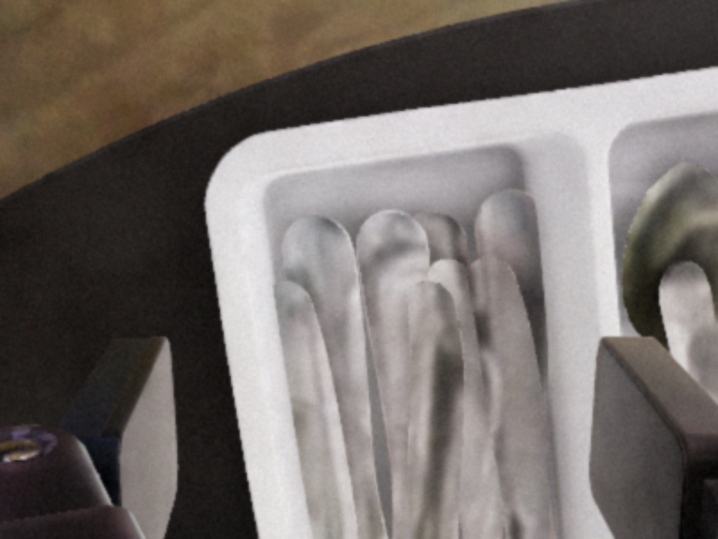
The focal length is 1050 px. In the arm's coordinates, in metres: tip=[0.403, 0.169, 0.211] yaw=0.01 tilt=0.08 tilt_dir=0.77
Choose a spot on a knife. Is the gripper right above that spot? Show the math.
Knife: pixel (516, 402)
Where the gripper would land: (318, 233)
Offset right in the picture ~ 0.058 m
Offset up in the picture ~ -0.051 m
Picture right, in the arm's axes = (cos(yaw), sin(yaw)) = (cos(0.01), sin(0.01)) = (1.000, 0.010)
Picture up, in the arm's axes = (-sin(yaw), cos(yaw)) = (-0.010, 1.000)
Move = offset right * picture right + offset up * picture up = 0.058 * (1.000, 0.010) + (-0.051) * (-0.010, 1.000) = (0.059, -0.050) m
New position = tip + move = (0.403, 0.169) + (0.059, -0.050) = (0.462, 0.119) m
Distance to move = sqrt(0.059**2 + (-0.050)**2) = 0.077 m
Lined up (within 0.02 m)? 0.077 >= 0.02, so no
